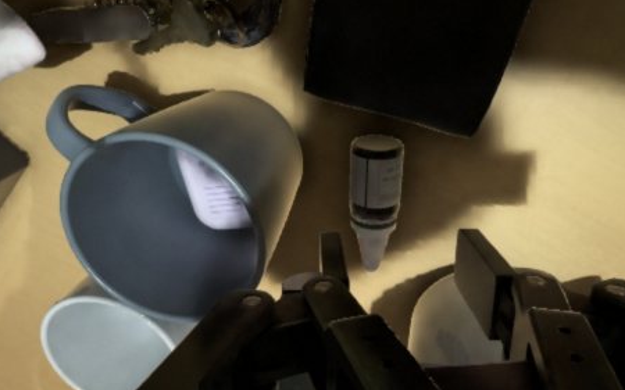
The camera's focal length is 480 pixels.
How far into the scene is the small dropper bottle at (381, 192), counting from the camera, in mm? Answer: The small dropper bottle at (381, 192) appears at a camera distance of 232 mm.
How far into the scene is the point at (465, 369), counting from the camera, in mm? Answer: The point at (465, 369) appears at a camera distance of 95 mm.
How far into the scene is the grey blue mug at (128, 197), counting from the camera, in mm? Answer: The grey blue mug at (128, 197) appears at a camera distance of 236 mm.
How far into the scene is the point at (88, 176), counting from the camera, in mm? Answer: The point at (88, 176) appears at a camera distance of 202 mm.
How far into the scene is the point at (115, 378), counting from the camera, in mm? Answer: The point at (115, 378) appears at a camera distance of 270 mm.
How far into the scene is the point at (228, 250), counting from the camera, in mm? Answer: The point at (228, 250) appears at a camera distance of 251 mm.
